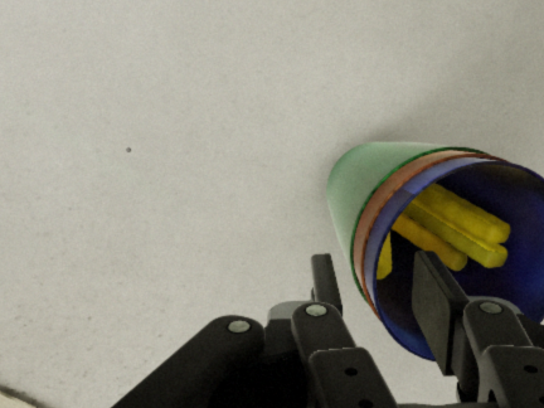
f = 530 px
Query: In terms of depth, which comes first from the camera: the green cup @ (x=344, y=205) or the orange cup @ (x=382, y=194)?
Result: The orange cup.
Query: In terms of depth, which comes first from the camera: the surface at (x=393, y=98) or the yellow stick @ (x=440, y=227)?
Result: The yellow stick @ (x=440, y=227).
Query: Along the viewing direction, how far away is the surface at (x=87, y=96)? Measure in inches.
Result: 9.9 inches.
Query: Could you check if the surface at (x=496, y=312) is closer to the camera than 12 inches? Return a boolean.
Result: True
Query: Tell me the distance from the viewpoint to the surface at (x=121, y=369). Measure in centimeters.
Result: 29.6 centimeters.
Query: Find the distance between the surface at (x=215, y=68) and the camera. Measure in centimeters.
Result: 25.7 centimeters.
